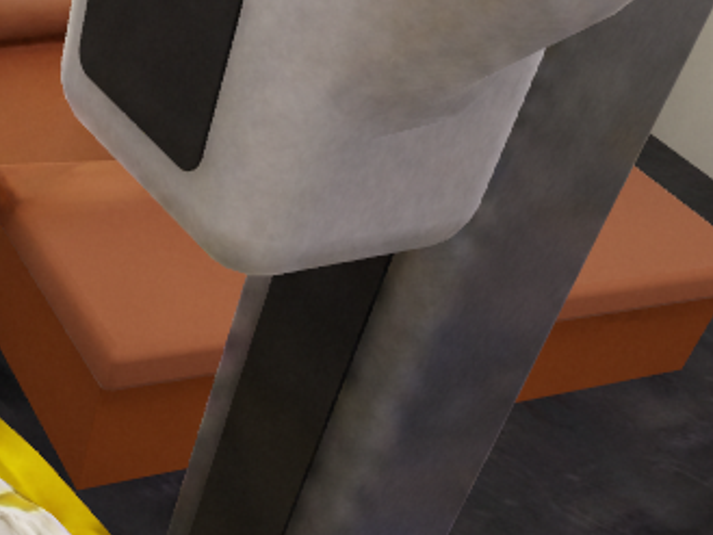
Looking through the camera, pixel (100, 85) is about sixty-one centimetres away.
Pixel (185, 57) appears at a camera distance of fifty-five centimetres.
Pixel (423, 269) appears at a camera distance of seventy-two centimetres.
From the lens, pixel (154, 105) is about fifty-seven centimetres away.
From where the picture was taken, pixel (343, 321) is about seventy-seven centimetres away.
